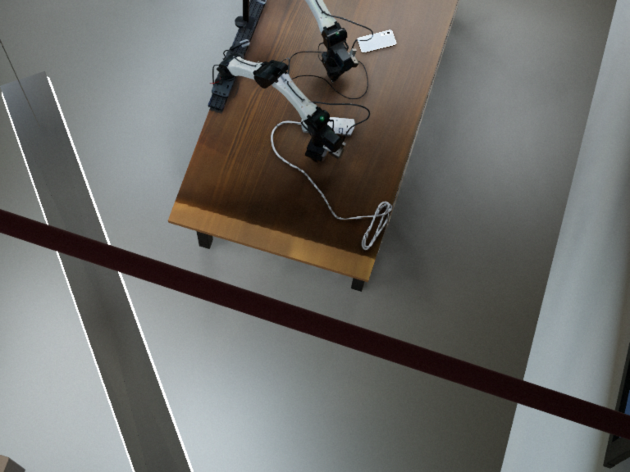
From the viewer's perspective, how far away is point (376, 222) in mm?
4358

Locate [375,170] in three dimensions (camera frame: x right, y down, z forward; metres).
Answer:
(0.233, -0.255, 4.431)

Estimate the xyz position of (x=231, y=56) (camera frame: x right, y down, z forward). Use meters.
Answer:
(-0.319, -0.689, 4.395)

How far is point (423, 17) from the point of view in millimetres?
4667

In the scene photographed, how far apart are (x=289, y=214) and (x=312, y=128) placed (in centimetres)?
37.0

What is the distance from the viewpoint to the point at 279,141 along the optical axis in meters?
4.461

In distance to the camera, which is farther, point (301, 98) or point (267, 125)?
point (267, 125)

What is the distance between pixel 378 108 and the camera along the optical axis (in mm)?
4521

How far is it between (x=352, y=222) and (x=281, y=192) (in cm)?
29.3

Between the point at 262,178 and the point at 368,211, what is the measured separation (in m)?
0.425

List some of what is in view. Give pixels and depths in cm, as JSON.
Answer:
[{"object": "phone", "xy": [380, 40], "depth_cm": 461.6}]

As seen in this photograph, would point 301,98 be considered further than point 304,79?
No

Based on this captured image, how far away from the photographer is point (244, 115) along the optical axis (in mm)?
4495

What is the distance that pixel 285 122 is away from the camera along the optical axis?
447.2cm

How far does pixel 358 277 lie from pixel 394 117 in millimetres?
677

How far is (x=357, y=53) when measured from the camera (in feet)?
15.097

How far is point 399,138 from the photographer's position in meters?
4.481
